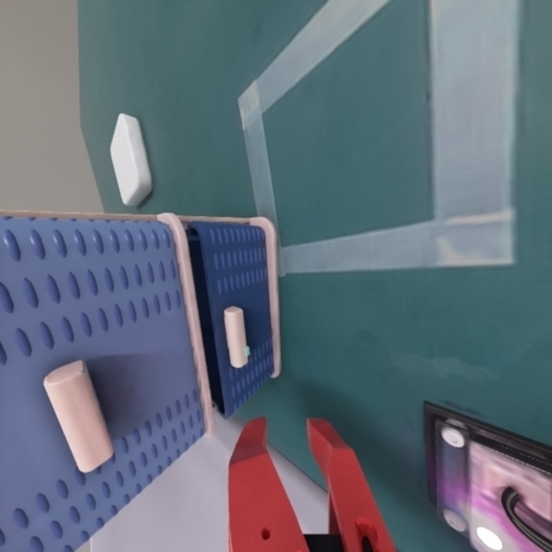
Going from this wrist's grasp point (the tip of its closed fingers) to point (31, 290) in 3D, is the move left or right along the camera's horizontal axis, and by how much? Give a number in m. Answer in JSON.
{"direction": "left", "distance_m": 0.074}

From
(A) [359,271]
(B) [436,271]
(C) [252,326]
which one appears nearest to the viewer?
(B) [436,271]

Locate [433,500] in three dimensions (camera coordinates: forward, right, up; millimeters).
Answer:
(92, 80, -114)

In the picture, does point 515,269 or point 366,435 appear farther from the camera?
point 366,435

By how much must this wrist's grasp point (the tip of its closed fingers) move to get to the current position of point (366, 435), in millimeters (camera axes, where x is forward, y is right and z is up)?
(21, 56, -25)

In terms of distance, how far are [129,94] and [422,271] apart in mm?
411

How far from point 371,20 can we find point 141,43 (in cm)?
27.8

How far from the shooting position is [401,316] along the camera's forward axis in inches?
3.43

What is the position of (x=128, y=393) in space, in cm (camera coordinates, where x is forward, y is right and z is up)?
(7.6, -6.2, -4.9)

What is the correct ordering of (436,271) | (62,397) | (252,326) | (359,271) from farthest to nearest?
(252,326)
(359,271)
(436,271)
(62,397)

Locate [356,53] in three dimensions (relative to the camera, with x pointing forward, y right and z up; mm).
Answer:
(78, 35, 96)

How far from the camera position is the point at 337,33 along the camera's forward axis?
81 millimetres

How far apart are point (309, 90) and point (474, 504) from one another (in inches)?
7.83

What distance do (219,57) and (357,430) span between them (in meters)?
0.275

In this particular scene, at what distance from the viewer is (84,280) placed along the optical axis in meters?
0.062

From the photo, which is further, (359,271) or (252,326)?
(252,326)

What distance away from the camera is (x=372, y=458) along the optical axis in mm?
114

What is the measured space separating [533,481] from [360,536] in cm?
6.6

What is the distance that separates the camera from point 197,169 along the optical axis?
18.0 cm

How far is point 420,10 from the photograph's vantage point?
64 millimetres

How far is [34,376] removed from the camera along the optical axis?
5.6 cm

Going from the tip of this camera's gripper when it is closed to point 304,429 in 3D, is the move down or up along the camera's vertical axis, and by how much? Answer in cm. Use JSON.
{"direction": "down", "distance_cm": 5.4}

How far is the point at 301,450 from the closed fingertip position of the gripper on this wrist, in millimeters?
107

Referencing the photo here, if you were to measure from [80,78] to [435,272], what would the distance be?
0.810 meters

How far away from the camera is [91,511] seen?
2.83 inches

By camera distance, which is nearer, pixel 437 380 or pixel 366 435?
pixel 437 380

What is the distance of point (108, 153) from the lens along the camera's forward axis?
409mm
